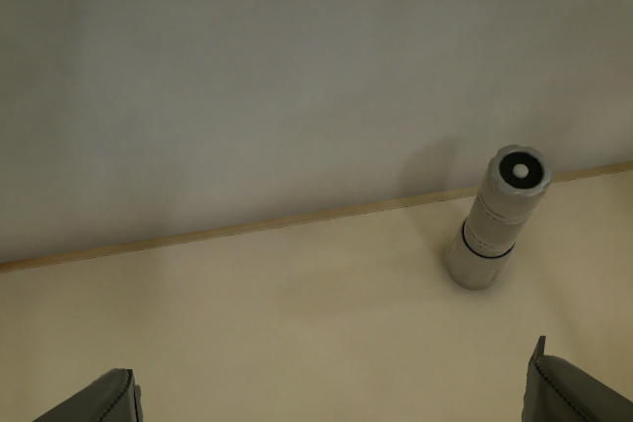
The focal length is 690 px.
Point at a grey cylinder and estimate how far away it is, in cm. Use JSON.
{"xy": [505, 171], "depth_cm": 28.6}
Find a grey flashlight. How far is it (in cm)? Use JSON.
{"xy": [475, 243], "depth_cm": 33.2}
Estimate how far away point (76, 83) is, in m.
0.258
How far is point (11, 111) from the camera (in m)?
0.266
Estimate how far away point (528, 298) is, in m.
0.372
